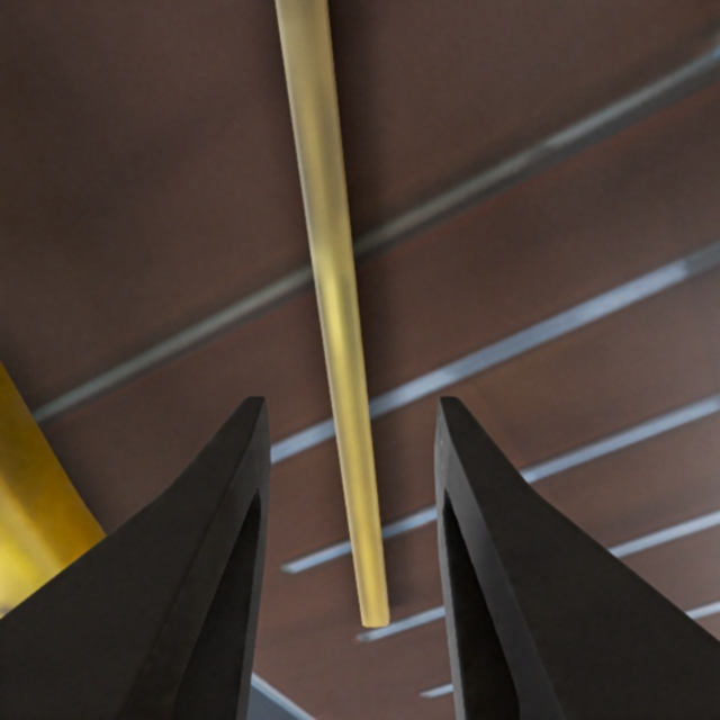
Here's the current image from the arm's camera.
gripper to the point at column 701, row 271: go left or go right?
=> Right
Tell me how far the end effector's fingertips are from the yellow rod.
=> 60 mm
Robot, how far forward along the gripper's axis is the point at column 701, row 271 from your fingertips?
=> 20 mm
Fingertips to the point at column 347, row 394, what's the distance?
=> 18 mm
